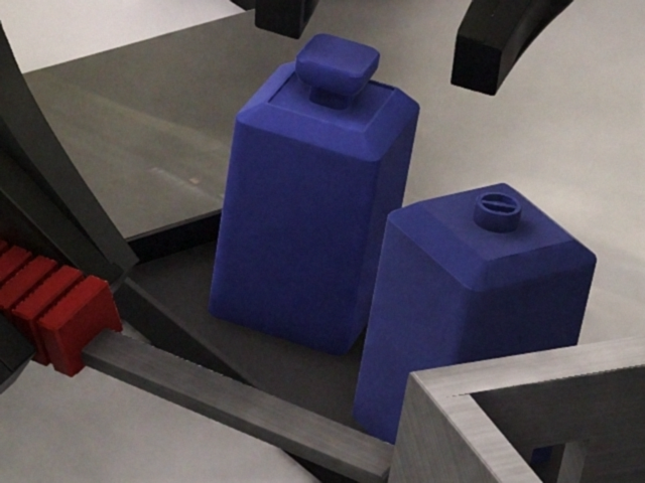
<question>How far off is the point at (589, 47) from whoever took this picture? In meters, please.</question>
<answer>~0.979 meters</answer>
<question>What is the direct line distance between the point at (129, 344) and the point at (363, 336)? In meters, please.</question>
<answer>~0.216 meters</answer>
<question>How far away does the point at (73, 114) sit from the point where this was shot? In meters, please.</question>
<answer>~0.880 meters</answer>
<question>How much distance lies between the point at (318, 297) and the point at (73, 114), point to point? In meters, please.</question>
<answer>~0.156 meters</answer>
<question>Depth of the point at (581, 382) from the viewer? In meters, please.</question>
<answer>~0.501 meters</answer>
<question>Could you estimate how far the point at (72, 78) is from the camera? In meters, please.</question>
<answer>~0.901 meters</answer>
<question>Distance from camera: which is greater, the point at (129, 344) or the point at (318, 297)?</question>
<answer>The point at (318, 297)</answer>
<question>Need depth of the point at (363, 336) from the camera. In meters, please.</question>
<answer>~0.782 meters</answer>
